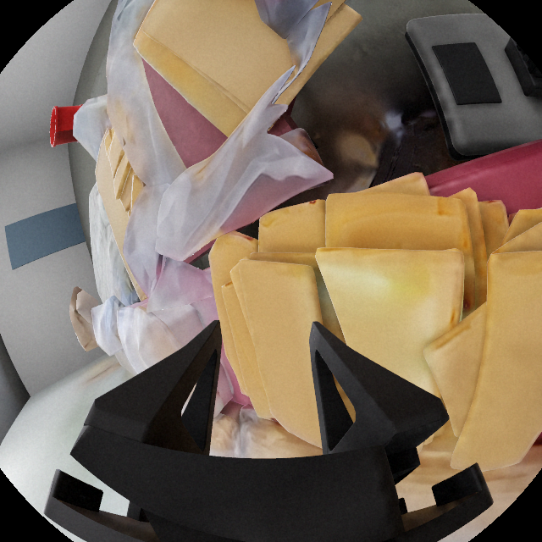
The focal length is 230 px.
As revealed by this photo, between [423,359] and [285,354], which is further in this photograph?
[285,354]

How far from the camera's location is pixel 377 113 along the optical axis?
0.638m

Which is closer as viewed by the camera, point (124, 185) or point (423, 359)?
point (423, 359)

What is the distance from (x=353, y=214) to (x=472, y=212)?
12.0cm

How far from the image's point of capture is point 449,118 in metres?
0.398

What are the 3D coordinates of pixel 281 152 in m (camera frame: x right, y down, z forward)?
(0.013, -0.145, 0.259)

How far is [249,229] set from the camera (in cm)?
118.0

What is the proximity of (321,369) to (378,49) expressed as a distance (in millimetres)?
1036

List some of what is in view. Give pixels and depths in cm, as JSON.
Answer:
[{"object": "translucent plastic sheet", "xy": [262, 162], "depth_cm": 27.0}]

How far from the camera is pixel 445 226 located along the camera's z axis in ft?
0.508

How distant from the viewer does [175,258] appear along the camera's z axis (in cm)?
38.1

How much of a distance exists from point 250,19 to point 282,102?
21.6 cm

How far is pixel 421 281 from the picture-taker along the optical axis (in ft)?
0.506

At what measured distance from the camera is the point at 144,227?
0.513 m

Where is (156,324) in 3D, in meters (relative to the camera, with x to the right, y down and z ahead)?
(-0.262, 0.123, 0.474)

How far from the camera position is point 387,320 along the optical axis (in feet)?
0.590

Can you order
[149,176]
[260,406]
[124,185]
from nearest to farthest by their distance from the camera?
[260,406], [149,176], [124,185]

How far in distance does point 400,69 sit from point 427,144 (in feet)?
1.010
